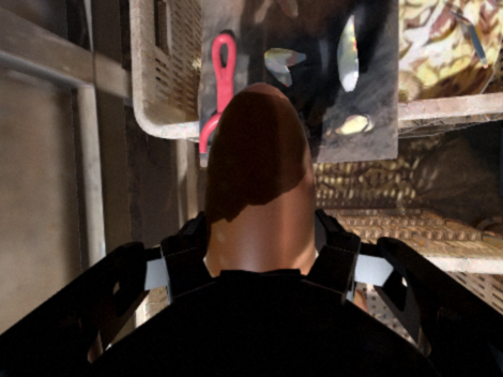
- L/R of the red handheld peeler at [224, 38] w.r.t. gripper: Left.
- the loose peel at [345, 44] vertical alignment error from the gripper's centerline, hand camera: Up 15.1 cm.
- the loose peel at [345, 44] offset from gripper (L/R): Right 8.7 cm.
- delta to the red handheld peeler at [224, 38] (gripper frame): Left 4.3 cm; up 16.7 cm; forward 12.6 cm.
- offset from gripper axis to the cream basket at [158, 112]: Left 15.5 cm; up 8.9 cm.
